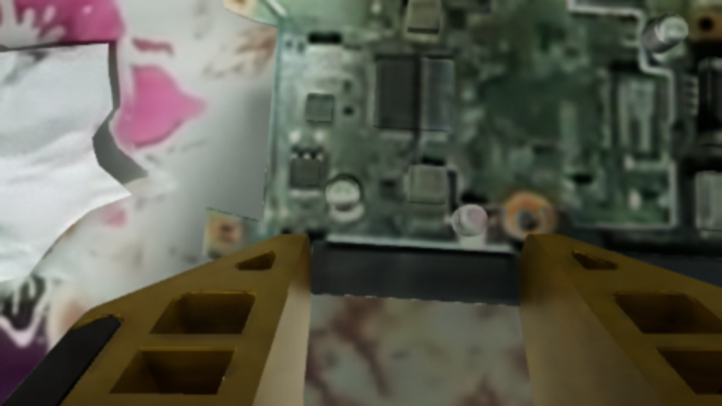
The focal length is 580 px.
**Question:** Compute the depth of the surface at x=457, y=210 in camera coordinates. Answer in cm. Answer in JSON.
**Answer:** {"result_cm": 10.6}

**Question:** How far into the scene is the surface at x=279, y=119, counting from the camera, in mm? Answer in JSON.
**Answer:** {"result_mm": 111}

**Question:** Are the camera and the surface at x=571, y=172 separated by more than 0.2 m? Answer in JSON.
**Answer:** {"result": false}

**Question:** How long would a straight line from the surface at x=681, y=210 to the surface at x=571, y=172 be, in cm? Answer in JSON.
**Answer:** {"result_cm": 2.2}

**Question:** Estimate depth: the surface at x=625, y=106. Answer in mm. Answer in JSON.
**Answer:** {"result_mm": 111}

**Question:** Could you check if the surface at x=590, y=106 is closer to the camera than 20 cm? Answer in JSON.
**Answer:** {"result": true}

